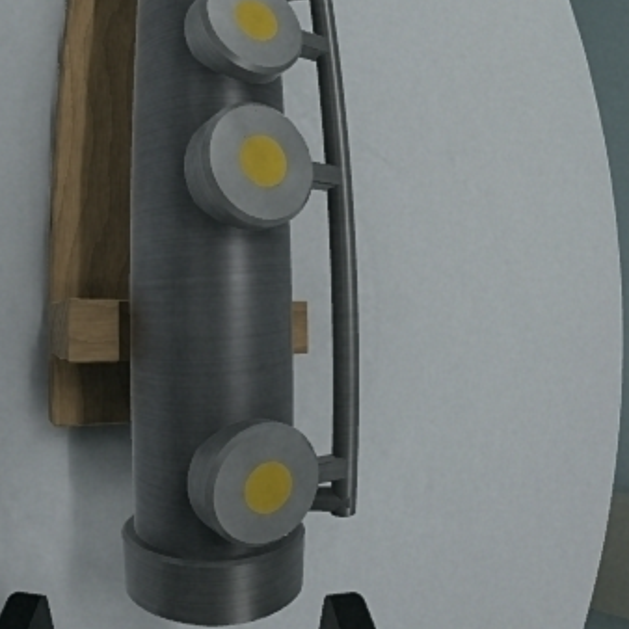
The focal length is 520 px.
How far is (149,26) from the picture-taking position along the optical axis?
0.088 meters

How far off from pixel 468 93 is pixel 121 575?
0.231m

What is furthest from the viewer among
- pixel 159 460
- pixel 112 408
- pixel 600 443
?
pixel 600 443

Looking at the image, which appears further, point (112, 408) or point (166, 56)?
point (112, 408)

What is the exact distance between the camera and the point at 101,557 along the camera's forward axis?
0.119m

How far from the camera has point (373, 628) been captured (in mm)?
74

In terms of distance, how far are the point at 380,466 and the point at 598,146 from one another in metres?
0.278

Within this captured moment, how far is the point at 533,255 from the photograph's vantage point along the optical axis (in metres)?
0.243

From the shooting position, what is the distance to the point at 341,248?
9.5 centimetres

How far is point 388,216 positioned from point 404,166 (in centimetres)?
2.3

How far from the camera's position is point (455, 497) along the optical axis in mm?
203

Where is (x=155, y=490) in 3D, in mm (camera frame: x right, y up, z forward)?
(-27, -32, 86)

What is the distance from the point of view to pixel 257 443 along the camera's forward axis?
0.082 meters

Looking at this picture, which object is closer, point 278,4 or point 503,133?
point 278,4

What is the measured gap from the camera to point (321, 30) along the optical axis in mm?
96

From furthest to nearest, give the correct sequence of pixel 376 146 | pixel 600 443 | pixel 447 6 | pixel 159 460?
pixel 600 443 → pixel 447 6 → pixel 376 146 → pixel 159 460

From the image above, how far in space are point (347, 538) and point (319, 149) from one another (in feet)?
0.427

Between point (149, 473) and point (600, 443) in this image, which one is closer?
point (149, 473)

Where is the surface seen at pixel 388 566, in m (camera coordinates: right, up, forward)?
(0.031, -0.094, 0.181)

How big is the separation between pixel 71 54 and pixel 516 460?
24.1 centimetres

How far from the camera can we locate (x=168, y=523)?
0.277ft

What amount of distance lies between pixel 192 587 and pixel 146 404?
34 mm

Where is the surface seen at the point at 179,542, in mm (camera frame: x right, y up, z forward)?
(-22, -41, 84)
